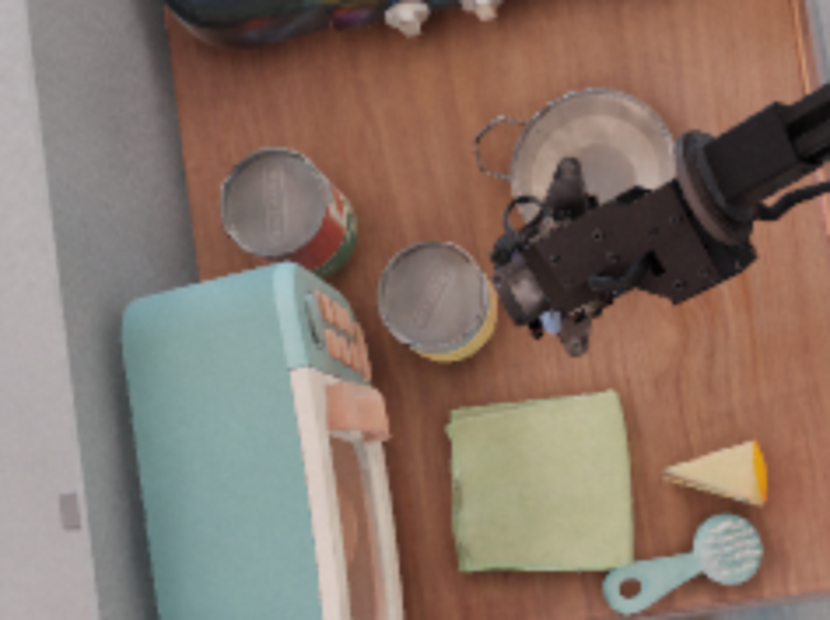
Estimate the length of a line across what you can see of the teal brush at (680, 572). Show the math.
True span ≈ 9.4 cm
Opposite edges: (613, 606), (755, 535)
Span in pixels = √((755 − 613)² + (606 − 535)²) = 159 px
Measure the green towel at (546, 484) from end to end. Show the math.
True span ≈ 10.8 cm
Opposite edges: (452, 491), (629, 479)
Span in pixels = √((629 − 452)² + (491 − 479)²) = 177 px
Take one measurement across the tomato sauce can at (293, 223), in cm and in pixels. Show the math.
True span ≈ 9.5 cm
Opposite edges: (235, 165), (339, 269)
Span in pixels = √((339 − 235)² + (269 − 165)²) = 147 px
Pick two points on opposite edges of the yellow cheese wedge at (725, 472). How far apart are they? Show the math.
True span ≈ 5.9 cm
Opposite edges: (662, 472), (766, 472)
Span in pixels = 766 − 662 = 104 px
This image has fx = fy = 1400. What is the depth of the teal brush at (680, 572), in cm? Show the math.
Distance from the camera = focal length × true span ÷ span in pixels = 1400 × 9.4 ÷ 159 = 82.8 cm
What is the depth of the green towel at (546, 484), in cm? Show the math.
Distance from the camera = focal length × true span ÷ span in pixels = 1400 × 10.8 ÷ 177 = 85.4 cm
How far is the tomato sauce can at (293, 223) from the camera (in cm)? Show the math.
Distance from the camera = focal length × true span ÷ span in pixels = 1400 × 9.5 ÷ 147 = 90.5 cm
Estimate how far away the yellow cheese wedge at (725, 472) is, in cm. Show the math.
Distance from the camera = focal length × true span ÷ span in pixels = 1400 × 5.9 ÷ 104 = 79.4 cm
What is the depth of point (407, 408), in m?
0.879
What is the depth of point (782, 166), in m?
0.537
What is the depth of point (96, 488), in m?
0.719
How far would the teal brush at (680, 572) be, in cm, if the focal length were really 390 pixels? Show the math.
Distance from the camera = focal length × true span ÷ span in pixels = 390 × 9.4 ÷ 159 = 23.1 cm
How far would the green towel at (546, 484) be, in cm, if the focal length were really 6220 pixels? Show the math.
Distance from the camera = focal length × true span ÷ span in pixels = 6220 × 10.8 ÷ 177 = 379.5 cm
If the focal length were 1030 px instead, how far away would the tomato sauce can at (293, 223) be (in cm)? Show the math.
Distance from the camera = focal length × true span ÷ span in pixels = 1030 × 9.5 ÷ 147 = 66.6 cm
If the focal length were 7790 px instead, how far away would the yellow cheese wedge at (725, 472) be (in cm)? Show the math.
Distance from the camera = focal length × true span ÷ span in pixels = 7790 × 5.9 ÷ 104 = 441.9 cm
